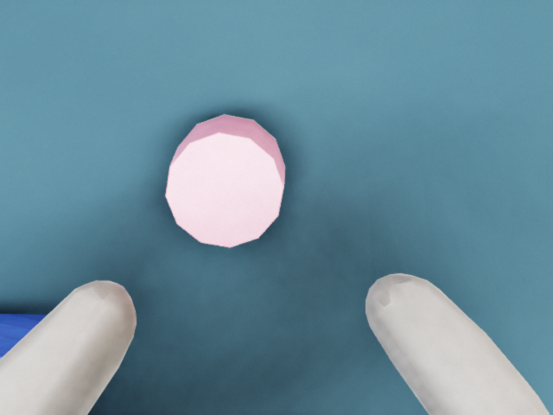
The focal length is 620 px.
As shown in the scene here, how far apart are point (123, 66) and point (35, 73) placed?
0.021 meters

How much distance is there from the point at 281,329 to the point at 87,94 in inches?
2.99

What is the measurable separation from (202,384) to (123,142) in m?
0.068

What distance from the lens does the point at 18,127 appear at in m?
0.147

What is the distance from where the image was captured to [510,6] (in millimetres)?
142

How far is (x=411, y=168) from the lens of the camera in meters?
0.152

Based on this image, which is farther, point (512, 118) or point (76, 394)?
point (512, 118)

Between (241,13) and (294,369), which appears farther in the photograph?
(294,369)

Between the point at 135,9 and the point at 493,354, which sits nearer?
the point at 493,354

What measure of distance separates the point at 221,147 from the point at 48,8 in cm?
5.4

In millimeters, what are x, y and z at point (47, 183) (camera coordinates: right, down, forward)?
(-56, -6, 150)

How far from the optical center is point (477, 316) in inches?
6.40

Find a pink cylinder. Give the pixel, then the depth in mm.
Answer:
(204, 190), 129 mm

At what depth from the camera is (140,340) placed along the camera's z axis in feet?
0.531

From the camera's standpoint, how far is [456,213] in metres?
0.155

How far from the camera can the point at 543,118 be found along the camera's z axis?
14.9 centimetres

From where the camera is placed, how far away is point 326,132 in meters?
0.149

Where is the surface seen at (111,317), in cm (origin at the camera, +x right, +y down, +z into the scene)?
(-2.7, 1.8, 10.2)
